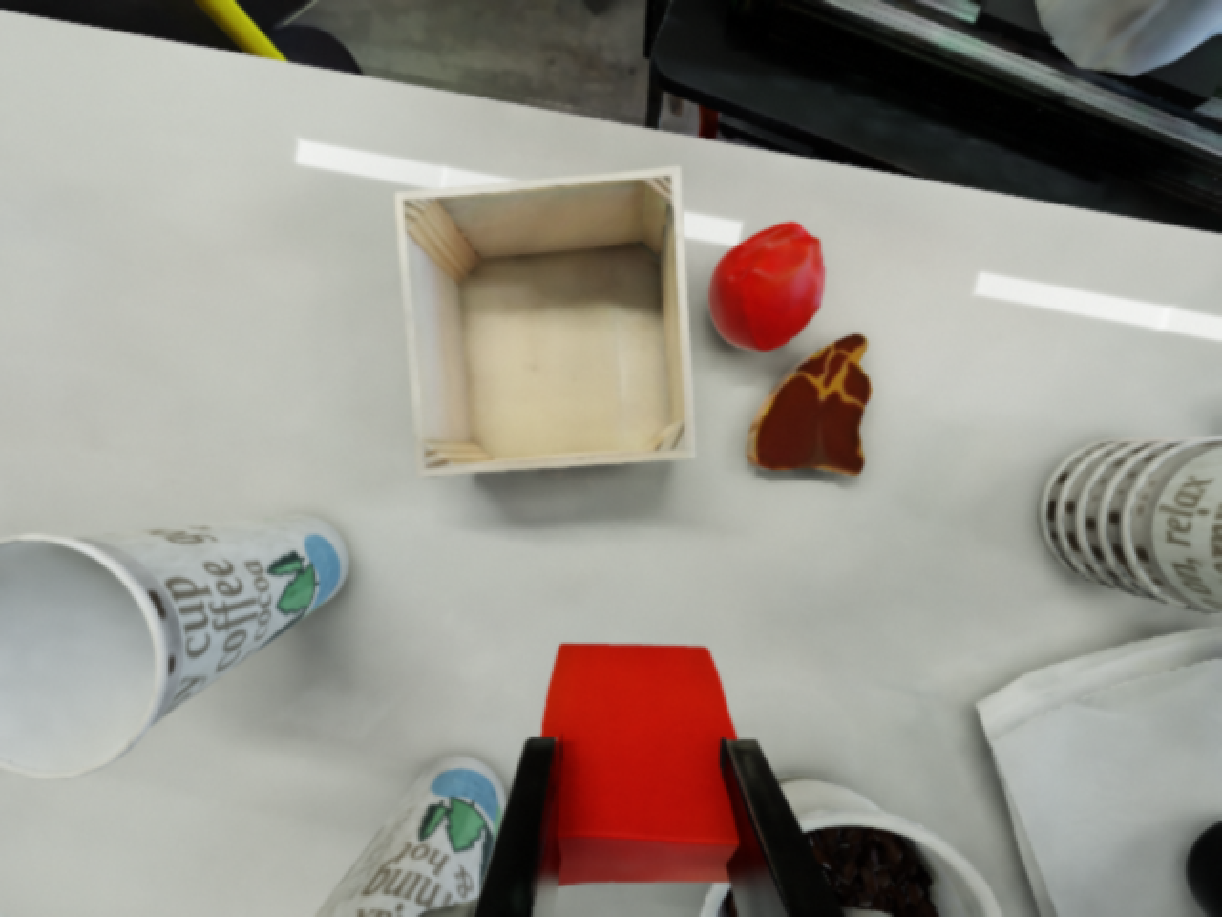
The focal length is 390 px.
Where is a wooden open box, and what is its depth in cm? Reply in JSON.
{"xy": [606, 373], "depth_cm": 23.9}
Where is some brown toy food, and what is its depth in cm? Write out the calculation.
Pixel: (800, 415)
Edges: (805, 467), (813, 353)
Size in pixels = sqrt((813 - 805)**2 + (467 - 353)**2) = 114 px
Real size ~ 6.6 cm
Depth = focal length * real size / size in pixels = 390 * 6.6 / 114 = 22.6 cm
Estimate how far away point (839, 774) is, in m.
0.249
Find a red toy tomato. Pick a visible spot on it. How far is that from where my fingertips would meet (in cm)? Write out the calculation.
Where the fingertips would meet: pixel (639, 786), depth ~ 7.6 cm
Red toy tomato: pixel (764, 272), depth ~ 18.8 cm
Ahead = object depth - fingertip depth = 18.8 - 7.6 = 11.2 cm
Right of the fingertips ~ 6.9 cm
Down from the fingertips ~ -15.4 cm
Total distance = sqrt(ahead**2 + right**2 + down**2) = sqrt(11.2**2 + 6.9**2 + (-15.4)**2) = 20.3 cm
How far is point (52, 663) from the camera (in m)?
0.165
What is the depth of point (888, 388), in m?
0.239
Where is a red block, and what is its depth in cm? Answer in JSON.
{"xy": [655, 799], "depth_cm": 6.9}
